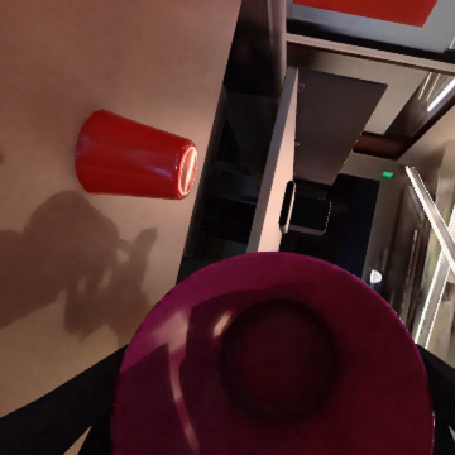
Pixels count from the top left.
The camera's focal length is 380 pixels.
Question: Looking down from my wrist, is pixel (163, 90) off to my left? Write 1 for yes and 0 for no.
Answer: 1

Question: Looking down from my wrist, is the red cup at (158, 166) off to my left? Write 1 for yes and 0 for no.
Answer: 1

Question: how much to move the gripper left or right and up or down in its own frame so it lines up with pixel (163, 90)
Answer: 14.0 cm to the left, then 4.8 cm up

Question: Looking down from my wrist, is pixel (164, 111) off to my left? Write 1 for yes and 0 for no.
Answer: 1

